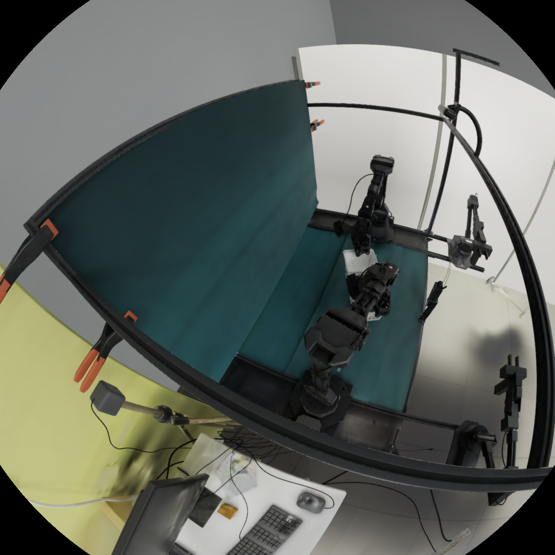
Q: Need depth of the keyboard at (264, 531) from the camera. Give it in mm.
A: 441 mm
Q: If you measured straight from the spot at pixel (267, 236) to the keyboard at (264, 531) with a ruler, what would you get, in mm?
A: 1157 mm
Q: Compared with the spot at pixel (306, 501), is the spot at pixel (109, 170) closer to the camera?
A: yep
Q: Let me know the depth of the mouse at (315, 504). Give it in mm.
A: 489 mm
